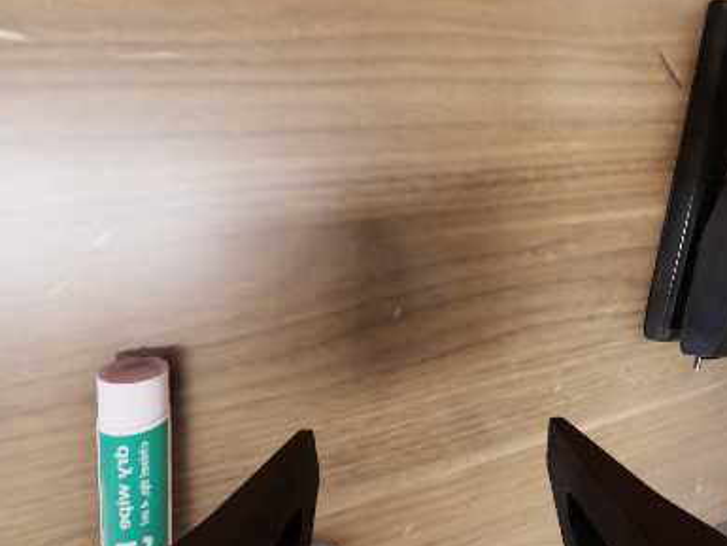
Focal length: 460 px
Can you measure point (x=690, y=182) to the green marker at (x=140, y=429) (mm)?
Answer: 225 mm
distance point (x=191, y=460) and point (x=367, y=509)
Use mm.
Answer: The distance is about 72 mm.
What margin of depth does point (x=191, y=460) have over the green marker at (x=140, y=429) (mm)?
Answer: Just about 26 mm.
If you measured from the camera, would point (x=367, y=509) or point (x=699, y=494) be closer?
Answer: Point (x=367, y=509), it seems.
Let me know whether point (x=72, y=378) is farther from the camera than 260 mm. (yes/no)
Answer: No
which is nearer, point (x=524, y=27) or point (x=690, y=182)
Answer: It's point (x=524, y=27).
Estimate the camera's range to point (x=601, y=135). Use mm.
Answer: Point (x=601, y=135) sits about 176 mm away.
